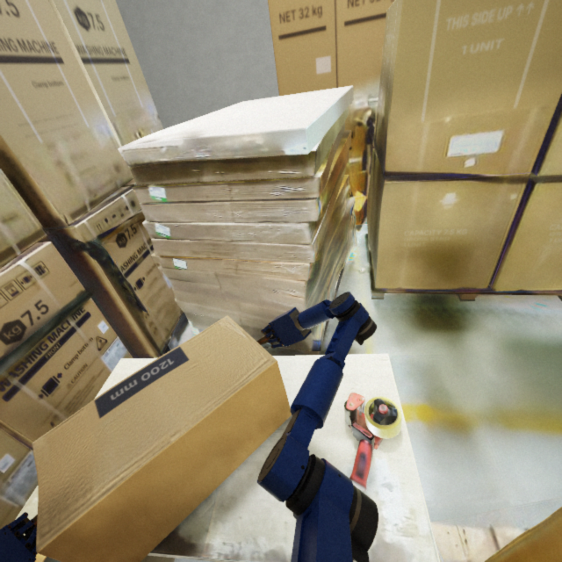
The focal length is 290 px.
Could you estimate how far pixel (92, 28) is from the camera?
A) 0.9 m B) 1.6 m
Answer: B
Is it pixel (258, 429) or pixel (191, 192) that's closer to the camera?
A) pixel (191, 192) B) pixel (258, 429)
Answer: B
Depth check: which is nearer the camera, the brown cardboard box located at (211, 382) or pixel (54, 125)?
A) pixel (54, 125) B) the brown cardboard box located at (211, 382)
Answer: B
i need the depth for pixel (162, 327)
A) 2.0 m B) 1.0 m
Answer: A
Please report the distance between the lens and pixel (196, 233).
A) 5.4 m B) 2.8 m C) 1.5 m D) 10.2 m
Answer: C
i need the depth for pixel (6, 4)
A) 2.4 m B) 0.3 m C) 1.2 m D) 0.6 m
Answer: C
